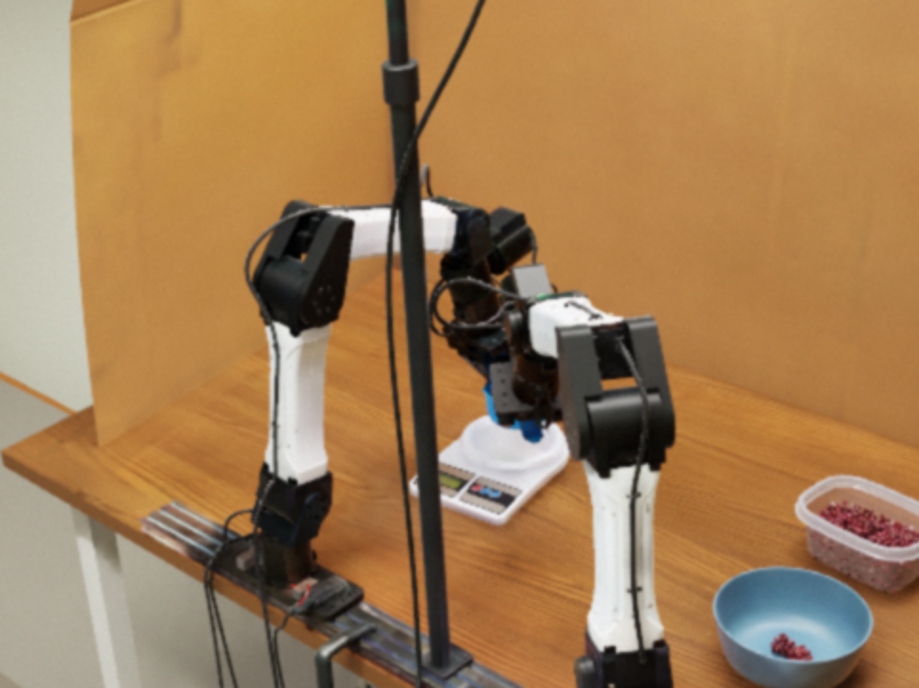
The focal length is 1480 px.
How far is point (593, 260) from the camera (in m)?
2.298
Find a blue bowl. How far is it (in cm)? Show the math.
Location: (792, 610)
Edge pixels: (716, 630), (871, 630)
Span in pixels = 871 - 716 = 155 px
Real span ≈ 16.7 cm
Distance = focal length · real span / span in pixels = 1480 · 16.7 / 155 = 159.5 cm
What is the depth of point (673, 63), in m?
2.052
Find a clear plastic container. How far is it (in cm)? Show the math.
Location: (815, 496)
Edge pixels: (843, 573), (886, 487)
Span in pixels = √((886 - 843)² + (573 - 487)²) = 96 px
Real span ≈ 12.2 cm
Distance = focal length · real span / span in pixels = 1480 · 12.2 / 96 = 188.1 cm
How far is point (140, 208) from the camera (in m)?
2.094
